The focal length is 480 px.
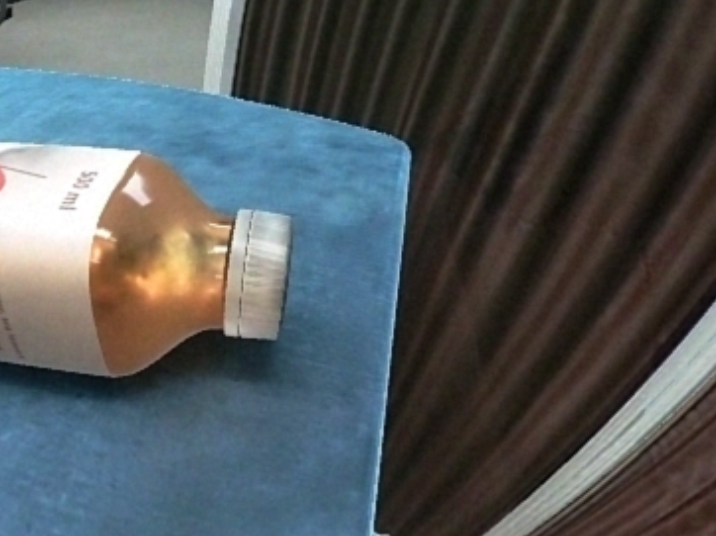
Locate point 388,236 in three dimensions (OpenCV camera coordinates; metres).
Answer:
(0.015, -0.015, 0.227)

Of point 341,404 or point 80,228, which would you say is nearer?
point 80,228

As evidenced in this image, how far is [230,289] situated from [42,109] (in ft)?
0.855

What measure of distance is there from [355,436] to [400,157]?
0.206 metres

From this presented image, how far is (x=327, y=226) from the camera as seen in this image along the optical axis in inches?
8.81

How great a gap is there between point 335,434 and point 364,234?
0.108 meters

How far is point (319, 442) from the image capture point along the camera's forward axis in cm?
13.6

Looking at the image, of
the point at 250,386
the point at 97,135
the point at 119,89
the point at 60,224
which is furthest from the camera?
the point at 119,89

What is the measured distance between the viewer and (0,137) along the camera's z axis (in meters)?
0.233

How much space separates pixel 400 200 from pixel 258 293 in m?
0.148

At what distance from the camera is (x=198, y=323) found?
129 millimetres

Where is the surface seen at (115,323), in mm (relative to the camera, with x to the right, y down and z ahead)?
(-62, 13, 110)

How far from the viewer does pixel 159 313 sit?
117 mm

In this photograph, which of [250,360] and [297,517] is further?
[250,360]

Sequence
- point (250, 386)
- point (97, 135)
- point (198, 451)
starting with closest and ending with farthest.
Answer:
point (198, 451), point (250, 386), point (97, 135)

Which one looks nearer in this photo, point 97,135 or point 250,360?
point 250,360

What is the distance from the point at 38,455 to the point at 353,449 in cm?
9.5

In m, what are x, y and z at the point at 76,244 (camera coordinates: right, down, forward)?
(-0.067, -0.007, 0.100)

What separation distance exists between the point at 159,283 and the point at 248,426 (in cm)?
5.1

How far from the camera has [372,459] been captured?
0.137 m

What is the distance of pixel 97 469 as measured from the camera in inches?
4.39

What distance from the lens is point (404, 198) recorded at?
0.867ft

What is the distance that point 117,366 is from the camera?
4.75 inches
